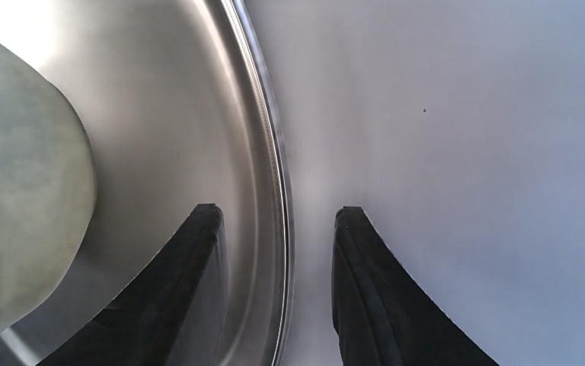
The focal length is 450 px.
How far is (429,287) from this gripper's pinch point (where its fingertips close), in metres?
0.04

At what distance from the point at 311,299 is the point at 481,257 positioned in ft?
0.16

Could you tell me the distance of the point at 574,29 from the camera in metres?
0.08

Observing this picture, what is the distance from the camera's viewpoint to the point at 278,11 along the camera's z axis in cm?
11.3

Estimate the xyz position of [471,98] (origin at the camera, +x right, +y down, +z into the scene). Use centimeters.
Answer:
(3.8, -1.8, 9.5)

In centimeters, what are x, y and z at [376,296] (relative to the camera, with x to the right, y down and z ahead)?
(1.2, 1.7, 6.6)

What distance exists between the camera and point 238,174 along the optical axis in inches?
5.13

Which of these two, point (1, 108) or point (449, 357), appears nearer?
point (449, 357)

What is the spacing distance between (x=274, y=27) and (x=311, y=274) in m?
0.07

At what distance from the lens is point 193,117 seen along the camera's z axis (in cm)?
13.4

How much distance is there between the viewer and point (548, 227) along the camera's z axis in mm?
94

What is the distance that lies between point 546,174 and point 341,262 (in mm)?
47

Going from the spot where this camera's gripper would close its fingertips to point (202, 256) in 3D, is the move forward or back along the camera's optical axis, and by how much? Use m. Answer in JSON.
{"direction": "back", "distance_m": 0.023}

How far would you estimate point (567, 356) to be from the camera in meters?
0.10

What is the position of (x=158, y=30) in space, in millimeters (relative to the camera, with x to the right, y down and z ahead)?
(-39, -45, 132)

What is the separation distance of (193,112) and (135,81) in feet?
0.08

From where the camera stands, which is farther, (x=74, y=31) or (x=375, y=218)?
(x=74, y=31)

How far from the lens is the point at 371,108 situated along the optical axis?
107mm

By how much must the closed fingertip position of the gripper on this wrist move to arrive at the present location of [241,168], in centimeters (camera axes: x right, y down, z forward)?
(-1.2, -1.7, 3.1)

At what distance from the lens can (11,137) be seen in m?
0.12

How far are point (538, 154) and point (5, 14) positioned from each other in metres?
0.18

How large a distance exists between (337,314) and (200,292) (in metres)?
0.03

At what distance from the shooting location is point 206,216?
0.09m

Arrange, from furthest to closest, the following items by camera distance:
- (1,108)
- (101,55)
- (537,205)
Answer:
(101,55), (1,108), (537,205)

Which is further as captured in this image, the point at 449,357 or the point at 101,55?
the point at 101,55

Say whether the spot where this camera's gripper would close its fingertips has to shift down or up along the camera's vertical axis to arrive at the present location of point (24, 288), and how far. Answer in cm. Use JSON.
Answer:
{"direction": "down", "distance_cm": 1.8}

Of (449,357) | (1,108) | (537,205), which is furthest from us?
(1,108)
